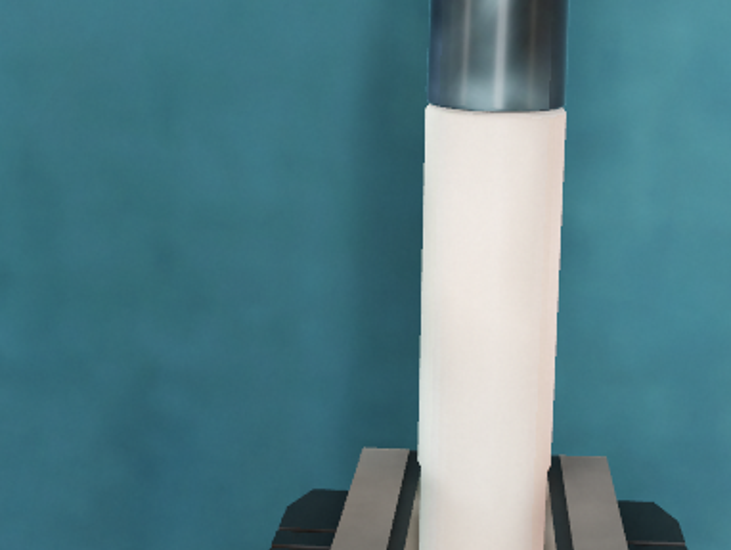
Tell me which of point column 452, row 449 and point column 33, row 198 is more distant from the lens.

Probably point column 33, row 198.

If I drew a straight line from point column 678, row 497 to point column 575, row 200, how long would it be?

~5.0 cm

does point column 513, row 41 sit closer to the lens than point column 324, row 219 does

Yes

What's the camera's distance to point column 561, row 407?

It's about 21.9 cm away.

Check whether the distance from the camera to point column 678, row 497 is below 50 cm.

Yes

